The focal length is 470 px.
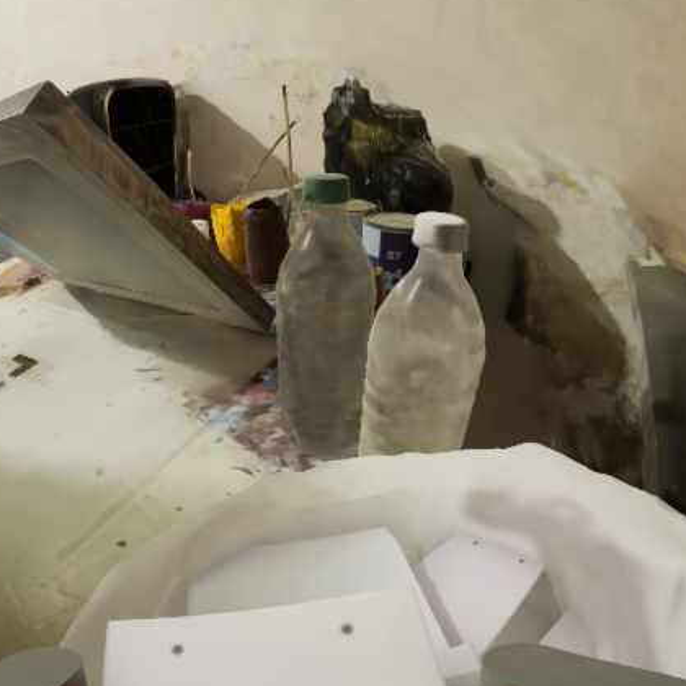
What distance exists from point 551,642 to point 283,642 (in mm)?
137

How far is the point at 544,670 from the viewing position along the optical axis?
75 mm

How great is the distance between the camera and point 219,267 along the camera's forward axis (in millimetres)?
422

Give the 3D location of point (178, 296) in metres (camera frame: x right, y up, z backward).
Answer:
(-0.188, 0.057, -0.520)

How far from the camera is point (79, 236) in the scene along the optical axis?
0.418 meters

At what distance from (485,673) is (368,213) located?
2.040ft

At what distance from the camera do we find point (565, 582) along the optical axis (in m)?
0.185

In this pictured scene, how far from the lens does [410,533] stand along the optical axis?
0.245 metres

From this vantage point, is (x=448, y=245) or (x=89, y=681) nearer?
(x=89, y=681)

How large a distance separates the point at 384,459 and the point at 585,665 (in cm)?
18.8

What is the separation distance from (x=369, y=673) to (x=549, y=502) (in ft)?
0.431

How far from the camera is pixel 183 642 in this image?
10.1cm

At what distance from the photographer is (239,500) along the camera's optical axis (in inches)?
8.92

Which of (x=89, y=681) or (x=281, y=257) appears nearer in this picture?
(x=89, y=681)

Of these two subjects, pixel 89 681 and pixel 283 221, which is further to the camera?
pixel 283 221

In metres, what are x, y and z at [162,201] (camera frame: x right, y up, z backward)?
(-0.136, 0.113, -0.335)

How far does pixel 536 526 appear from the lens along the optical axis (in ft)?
0.654

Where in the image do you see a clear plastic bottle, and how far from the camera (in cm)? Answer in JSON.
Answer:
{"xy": [322, 389], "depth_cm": 33.7}
